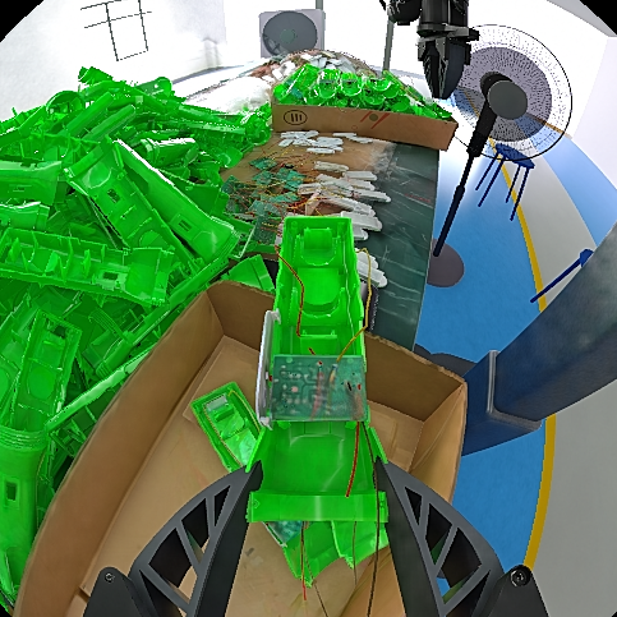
[INFO] planar end effector move to the green housing at (132, 217): 16.6 centimeters to the left, 9.3 centimeters up
[INFO] hand lateral shift for the green circuit board at (298, 397): 0.7 centimeters to the left
[INFO] fingertip approach distance the green circuit board at (298, 397): 1.5 centimeters
